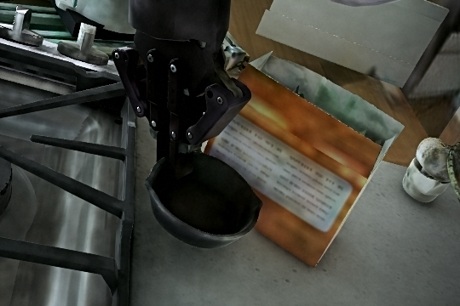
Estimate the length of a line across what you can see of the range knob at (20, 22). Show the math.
Actual size ≈ 3.9 cm
Edge pixels: (15, 42), (25, 7)
Size in pixels = sqrt((25 - 15)^2 + (42 - 7)^2) = 36 px
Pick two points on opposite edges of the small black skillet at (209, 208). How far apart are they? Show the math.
Actual size ≈ 9.3 cm
Edge pixels: (160, 159), (239, 238)
Size in pixels = sqrt((239 - 160)^2 + (238 - 159)^2) = 112 px
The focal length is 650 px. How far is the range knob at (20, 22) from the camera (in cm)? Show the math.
Depth = focal length * actual size / size in pixels = 650 * 3.9 / 36 = 70.4 cm
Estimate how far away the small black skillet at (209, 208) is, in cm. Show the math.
Depth = focal length * actual size / size in pixels = 650 * 9.3 / 112 = 54.0 cm
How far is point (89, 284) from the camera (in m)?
0.468
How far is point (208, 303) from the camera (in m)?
0.503
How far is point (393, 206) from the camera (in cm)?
71.7
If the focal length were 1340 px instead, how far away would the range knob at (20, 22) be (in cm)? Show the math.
Depth = focal length * actual size / size in pixels = 1340 * 3.9 / 36 = 145.2 cm
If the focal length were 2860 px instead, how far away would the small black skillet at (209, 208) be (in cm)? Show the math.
Depth = focal length * actual size / size in pixels = 2860 * 9.3 / 112 = 237.5 cm
